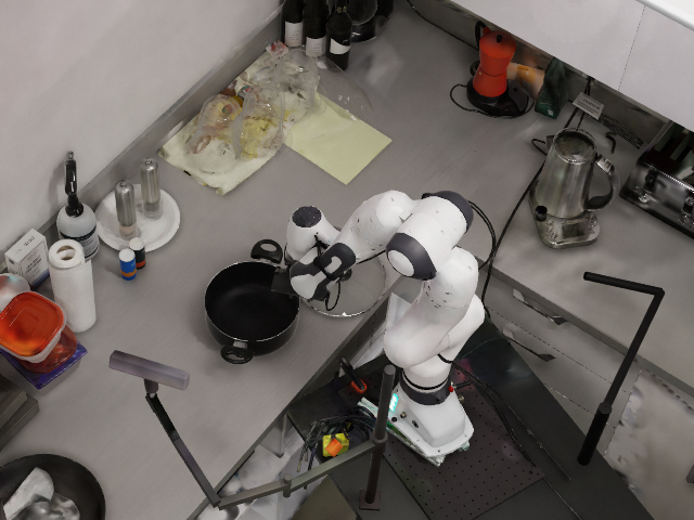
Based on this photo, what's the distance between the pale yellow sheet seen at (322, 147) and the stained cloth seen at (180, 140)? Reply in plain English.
That's roughly 0.40 meters.
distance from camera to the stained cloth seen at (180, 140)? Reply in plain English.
Around 4.20 meters.
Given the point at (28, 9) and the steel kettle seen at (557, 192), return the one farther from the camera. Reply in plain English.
The steel kettle seen at (557, 192), I'd say.
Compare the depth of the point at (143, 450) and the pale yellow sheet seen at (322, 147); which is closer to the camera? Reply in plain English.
The point at (143, 450).
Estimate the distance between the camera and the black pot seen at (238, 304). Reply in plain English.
It's roughly 3.91 meters from the lens.
